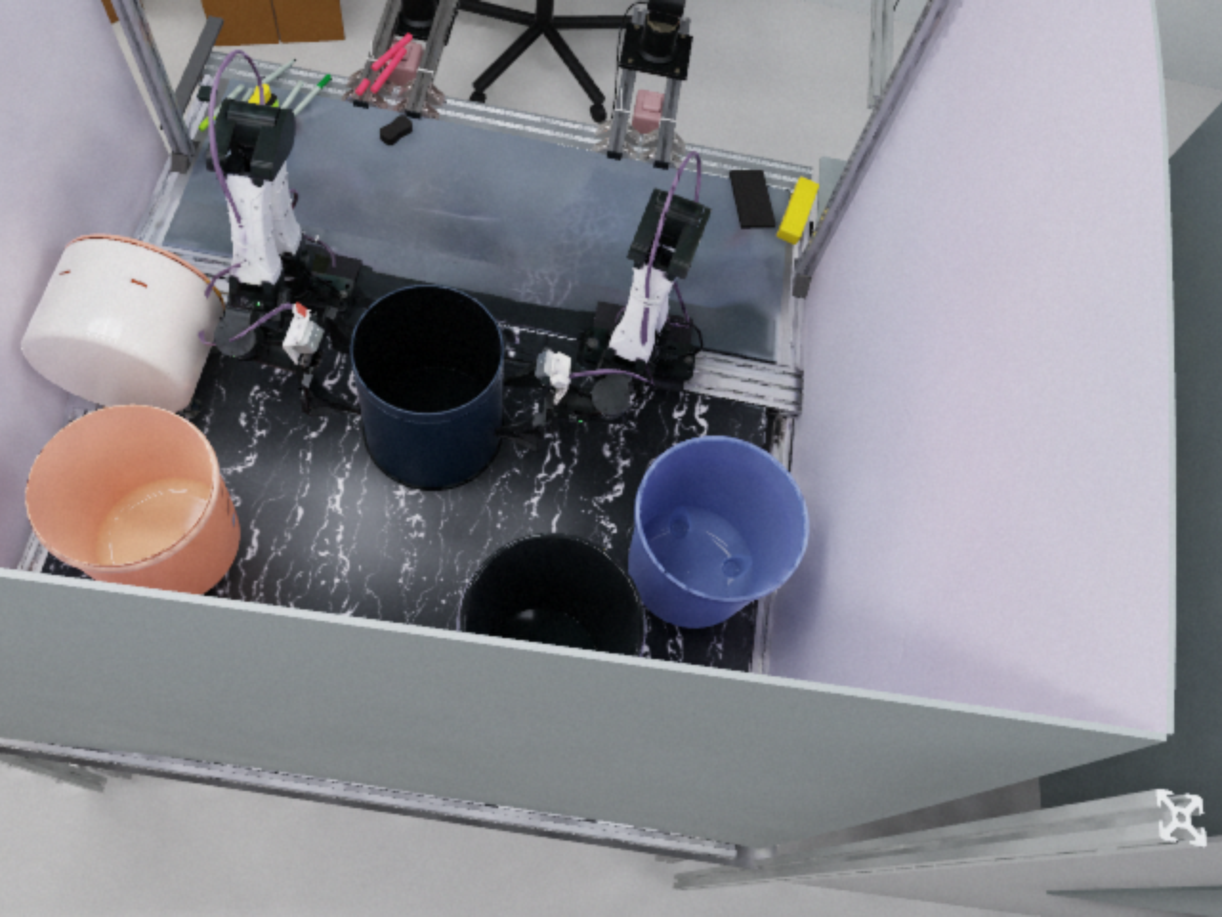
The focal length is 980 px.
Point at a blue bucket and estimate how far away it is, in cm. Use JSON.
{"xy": [730, 537], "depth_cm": 162.9}
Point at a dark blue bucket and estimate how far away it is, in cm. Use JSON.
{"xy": [449, 425], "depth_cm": 142.4}
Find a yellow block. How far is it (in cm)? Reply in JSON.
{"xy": [797, 203], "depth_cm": 194.0}
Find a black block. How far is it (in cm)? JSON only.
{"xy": [751, 218], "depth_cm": 193.2}
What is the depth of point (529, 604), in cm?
152.9
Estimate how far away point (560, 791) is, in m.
1.231
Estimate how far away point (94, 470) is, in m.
1.431
